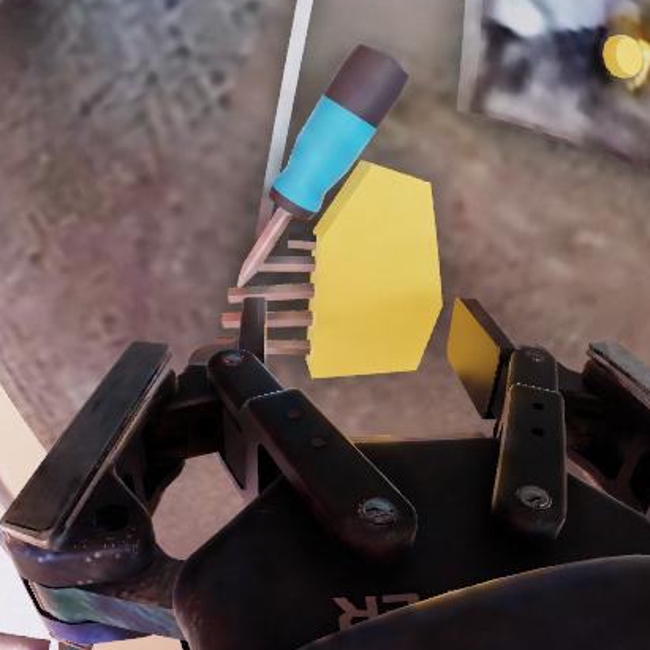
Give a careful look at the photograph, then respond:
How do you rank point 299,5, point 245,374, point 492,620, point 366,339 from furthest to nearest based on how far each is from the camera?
point 366,339, point 299,5, point 245,374, point 492,620

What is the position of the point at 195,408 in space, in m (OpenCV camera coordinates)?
(-0.028, 0.018, 0.114)

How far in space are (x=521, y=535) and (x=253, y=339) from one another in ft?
0.267

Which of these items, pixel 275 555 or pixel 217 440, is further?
pixel 217 440

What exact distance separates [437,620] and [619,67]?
17.8 cm

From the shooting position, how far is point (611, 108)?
6.30 inches

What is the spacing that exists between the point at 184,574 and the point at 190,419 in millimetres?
48

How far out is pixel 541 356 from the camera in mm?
126

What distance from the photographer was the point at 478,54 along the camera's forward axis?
5.96 inches

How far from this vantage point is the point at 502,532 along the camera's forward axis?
2.99 inches

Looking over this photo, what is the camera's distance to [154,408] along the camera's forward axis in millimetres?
105

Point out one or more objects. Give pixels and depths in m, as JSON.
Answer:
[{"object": "short blue screwdriver", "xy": [345, 108], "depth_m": 0.151}, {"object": "long thin rod", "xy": [287, 87], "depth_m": 0.162}]

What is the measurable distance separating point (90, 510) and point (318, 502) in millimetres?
35

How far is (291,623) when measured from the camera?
2.46 inches

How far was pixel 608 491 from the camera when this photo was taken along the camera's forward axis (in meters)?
0.118

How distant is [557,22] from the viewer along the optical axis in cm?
14.7

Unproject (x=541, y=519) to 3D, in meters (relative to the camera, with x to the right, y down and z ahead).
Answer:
(0.033, 0.029, 0.073)

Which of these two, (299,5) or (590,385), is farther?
(299,5)
